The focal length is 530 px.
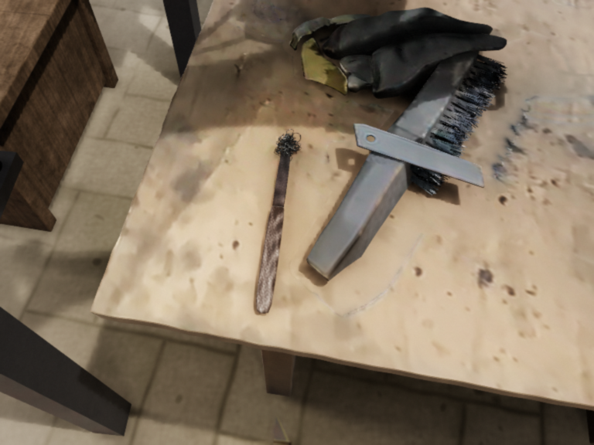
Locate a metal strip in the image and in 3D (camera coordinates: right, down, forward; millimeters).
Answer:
[398,148], at (65, -47, 339)

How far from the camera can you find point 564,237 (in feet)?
1.132

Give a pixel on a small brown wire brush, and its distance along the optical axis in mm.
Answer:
(266, 294), 311 mm

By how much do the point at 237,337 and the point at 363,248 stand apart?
3.70 inches

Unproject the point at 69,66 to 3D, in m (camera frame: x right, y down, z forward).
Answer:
(-0.367, -0.253, 0.862)

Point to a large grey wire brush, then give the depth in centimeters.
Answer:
(378, 178), 33.2 centimeters

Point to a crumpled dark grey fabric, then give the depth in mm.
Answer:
(376, 60), 399 mm

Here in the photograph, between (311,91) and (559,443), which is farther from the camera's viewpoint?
(559,443)

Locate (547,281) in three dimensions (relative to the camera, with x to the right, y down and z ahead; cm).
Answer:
(15.5, 3.7, 33.0)

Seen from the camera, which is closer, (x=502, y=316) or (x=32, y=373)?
(x=502, y=316)

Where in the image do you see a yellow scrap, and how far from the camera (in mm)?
[312,56], 414 mm

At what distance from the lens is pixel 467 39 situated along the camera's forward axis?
1.270ft

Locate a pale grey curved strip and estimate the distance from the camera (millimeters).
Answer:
[297, 32], 421 millimeters

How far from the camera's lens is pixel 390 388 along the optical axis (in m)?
0.763

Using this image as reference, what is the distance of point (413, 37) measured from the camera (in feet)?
1.320

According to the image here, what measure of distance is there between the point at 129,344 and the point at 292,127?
1.740ft

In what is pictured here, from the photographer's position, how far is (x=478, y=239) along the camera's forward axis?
13.49 inches

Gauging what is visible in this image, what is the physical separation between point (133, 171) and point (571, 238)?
753 millimetres

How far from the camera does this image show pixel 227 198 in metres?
0.353

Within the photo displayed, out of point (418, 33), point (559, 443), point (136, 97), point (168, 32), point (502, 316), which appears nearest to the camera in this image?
point (502, 316)

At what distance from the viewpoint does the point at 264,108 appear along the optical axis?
39.1cm

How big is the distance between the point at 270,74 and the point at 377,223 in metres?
0.152

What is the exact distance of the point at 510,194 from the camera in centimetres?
36.0
